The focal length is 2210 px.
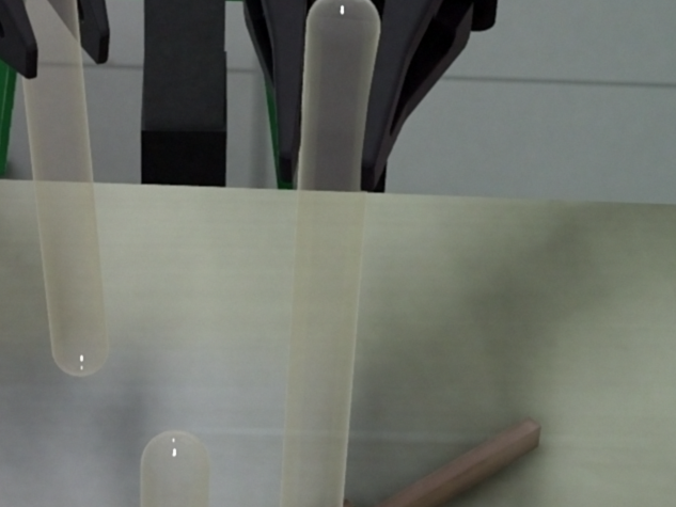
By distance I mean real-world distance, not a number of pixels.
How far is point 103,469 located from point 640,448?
0.222 meters

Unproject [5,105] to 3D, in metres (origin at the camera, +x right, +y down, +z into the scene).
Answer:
(-0.320, -0.143, 2.120)

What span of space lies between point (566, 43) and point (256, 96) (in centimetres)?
35.6

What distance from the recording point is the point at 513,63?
2.385 m

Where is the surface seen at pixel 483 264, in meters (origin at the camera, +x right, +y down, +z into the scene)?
(0.066, 0.005, 1.004)

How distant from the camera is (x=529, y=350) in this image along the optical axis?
96.1cm

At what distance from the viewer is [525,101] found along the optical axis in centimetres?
233.3

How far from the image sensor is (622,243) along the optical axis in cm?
102.0

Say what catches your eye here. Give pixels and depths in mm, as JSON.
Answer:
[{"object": "wooden test tube holder", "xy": [498, 449], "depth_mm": 897}, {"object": "clear empty test tube", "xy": [314, 424], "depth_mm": 646}]

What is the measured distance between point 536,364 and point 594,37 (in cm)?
151.5

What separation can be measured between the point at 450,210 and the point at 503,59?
1.378m

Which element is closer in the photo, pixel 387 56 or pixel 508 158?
pixel 387 56

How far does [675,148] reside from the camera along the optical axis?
7.496ft

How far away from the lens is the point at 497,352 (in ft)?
3.147

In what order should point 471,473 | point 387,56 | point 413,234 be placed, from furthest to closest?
1. point 413,234
2. point 471,473
3. point 387,56

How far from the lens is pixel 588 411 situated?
0.935m

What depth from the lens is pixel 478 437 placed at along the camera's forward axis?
3.017 feet

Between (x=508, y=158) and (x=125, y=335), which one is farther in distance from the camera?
(x=508, y=158)
